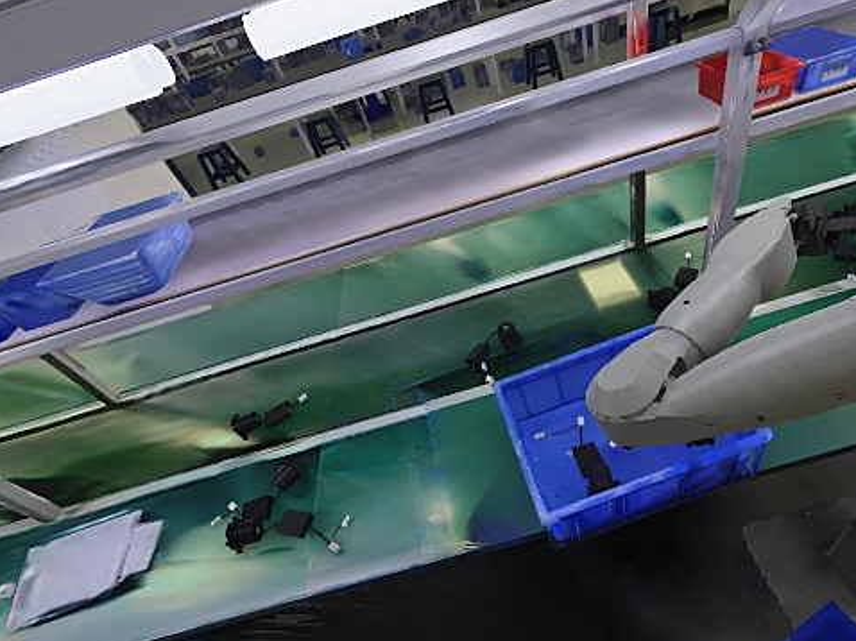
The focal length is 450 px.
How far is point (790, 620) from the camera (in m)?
1.201
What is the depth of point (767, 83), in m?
0.884
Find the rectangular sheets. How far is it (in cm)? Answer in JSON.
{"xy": [97, 568], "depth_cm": 118.1}
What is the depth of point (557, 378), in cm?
113.3
